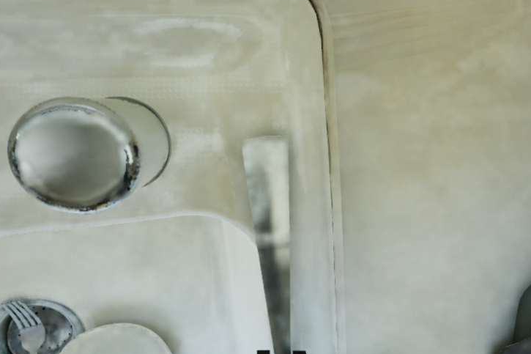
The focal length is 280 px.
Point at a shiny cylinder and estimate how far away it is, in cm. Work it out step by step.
Location: (102, 145)
Opposite edges: (89, 97), (89, 214)
Span in pixels = 214 - 97 = 117 px
Actual span: about 3.9 cm
Distance from the camera = focal length * actual span / span in pixels = 280 * 3.9 / 117 = 9.3 cm
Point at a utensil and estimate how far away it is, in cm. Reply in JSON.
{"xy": [33, 338], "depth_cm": 34.8}
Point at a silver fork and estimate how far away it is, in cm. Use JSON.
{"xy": [275, 259], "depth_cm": 12.7}
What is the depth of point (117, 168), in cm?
9.2
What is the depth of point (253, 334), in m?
0.248
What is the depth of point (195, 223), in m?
0.345
